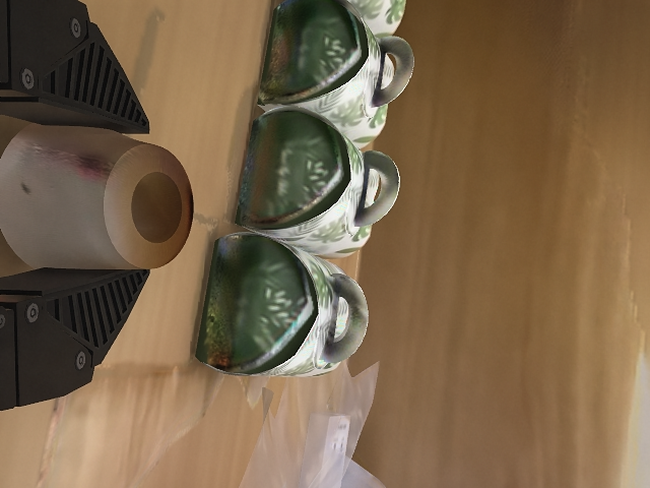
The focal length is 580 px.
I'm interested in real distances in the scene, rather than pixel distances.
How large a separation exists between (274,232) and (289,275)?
2.9 cm

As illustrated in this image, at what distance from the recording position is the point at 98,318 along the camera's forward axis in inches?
6.65

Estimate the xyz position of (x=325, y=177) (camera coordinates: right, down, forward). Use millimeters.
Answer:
(0, -35, 308)

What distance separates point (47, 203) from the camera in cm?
16.8

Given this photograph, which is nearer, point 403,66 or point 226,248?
point 226,248

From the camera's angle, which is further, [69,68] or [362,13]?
[362,13]

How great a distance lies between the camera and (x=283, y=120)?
311mm

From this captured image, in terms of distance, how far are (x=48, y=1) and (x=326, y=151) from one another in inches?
7.25

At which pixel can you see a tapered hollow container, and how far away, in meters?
(61, 225), 0.169 meters

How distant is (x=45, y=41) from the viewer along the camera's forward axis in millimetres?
138

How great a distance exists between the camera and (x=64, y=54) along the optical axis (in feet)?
0.480

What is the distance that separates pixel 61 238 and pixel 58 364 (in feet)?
0.136

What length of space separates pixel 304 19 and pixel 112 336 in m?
0.217

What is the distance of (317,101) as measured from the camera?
1.007ft

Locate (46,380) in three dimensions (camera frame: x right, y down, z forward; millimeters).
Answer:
(-68, 33, 141)

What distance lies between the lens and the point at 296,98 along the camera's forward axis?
1.026 feet

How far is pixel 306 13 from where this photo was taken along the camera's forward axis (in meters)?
0.322

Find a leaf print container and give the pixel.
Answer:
(335, 218)

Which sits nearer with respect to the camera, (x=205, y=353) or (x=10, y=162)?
(x=10, y=162)
